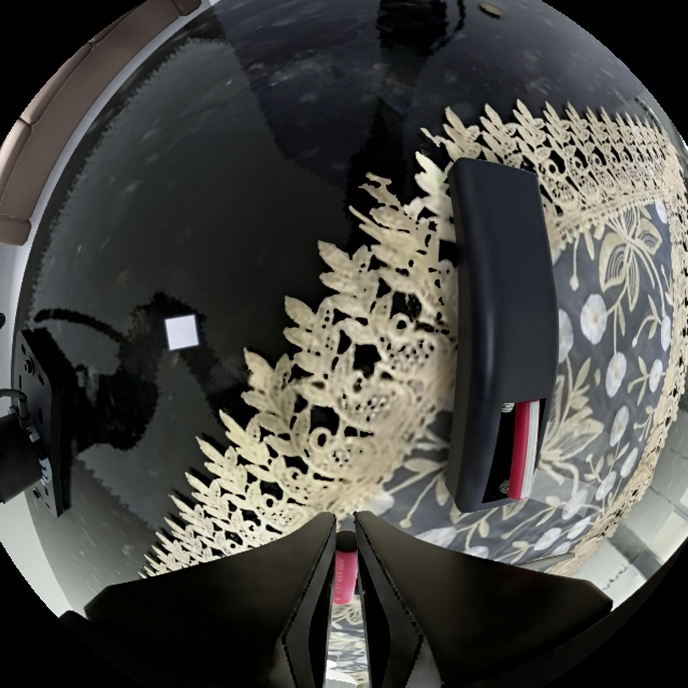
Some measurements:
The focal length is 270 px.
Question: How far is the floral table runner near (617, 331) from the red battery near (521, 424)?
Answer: Roughly 10.2 cm.

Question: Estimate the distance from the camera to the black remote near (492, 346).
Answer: Looks like 8.4 cm.

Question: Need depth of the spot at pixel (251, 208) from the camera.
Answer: 10.2 cm.

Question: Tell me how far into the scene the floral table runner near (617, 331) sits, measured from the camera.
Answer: I'd estimate 10.4 cm.

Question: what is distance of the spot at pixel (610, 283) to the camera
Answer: Roughly 10.0 cm.

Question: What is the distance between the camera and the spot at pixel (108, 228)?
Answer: It's about 10.2 cm away.

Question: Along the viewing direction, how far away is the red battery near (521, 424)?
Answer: Close to 8.8 cm.

